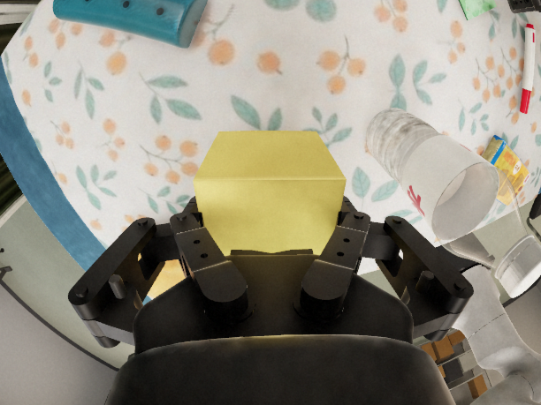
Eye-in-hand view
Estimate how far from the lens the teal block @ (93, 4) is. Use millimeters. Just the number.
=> 125
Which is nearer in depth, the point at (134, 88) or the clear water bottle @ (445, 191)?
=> clear water bottle @ (445, 191)
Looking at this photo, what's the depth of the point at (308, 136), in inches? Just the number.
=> 6.1
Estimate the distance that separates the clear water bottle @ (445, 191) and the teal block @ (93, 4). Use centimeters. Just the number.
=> 32.0
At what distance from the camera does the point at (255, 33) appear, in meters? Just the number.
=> 0.190
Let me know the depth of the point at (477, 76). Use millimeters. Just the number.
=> 196
